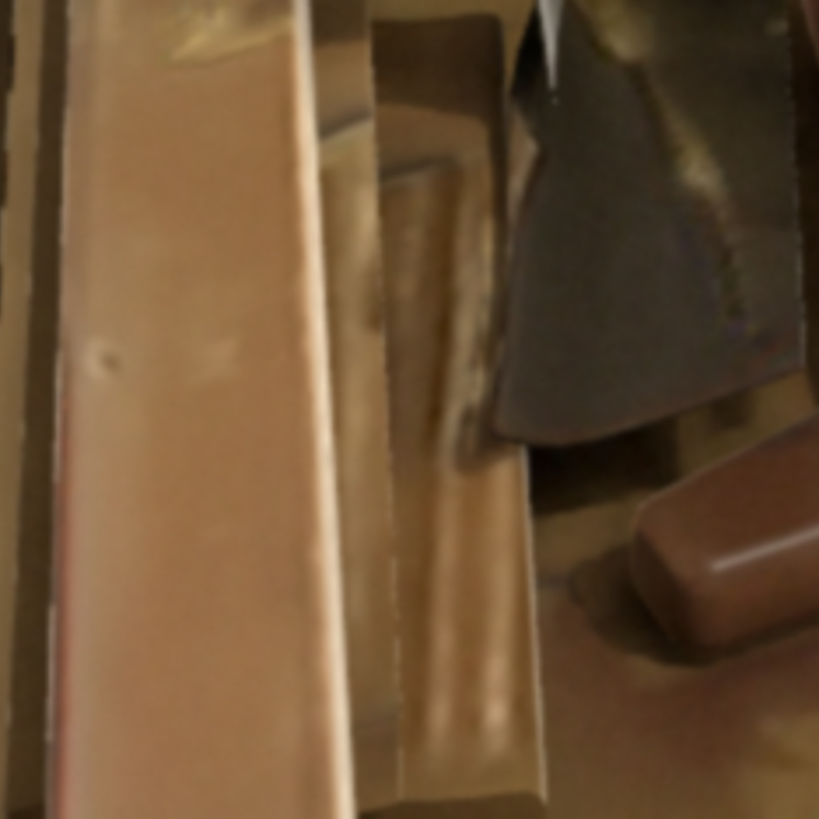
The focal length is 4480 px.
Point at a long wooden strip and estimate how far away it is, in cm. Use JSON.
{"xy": [166, 453], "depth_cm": 59.2}
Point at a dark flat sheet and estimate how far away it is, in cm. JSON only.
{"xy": [631, 327], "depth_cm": 69.3}
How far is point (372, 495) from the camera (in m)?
0.627
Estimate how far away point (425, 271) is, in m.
0.703
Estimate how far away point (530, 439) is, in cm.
66.6
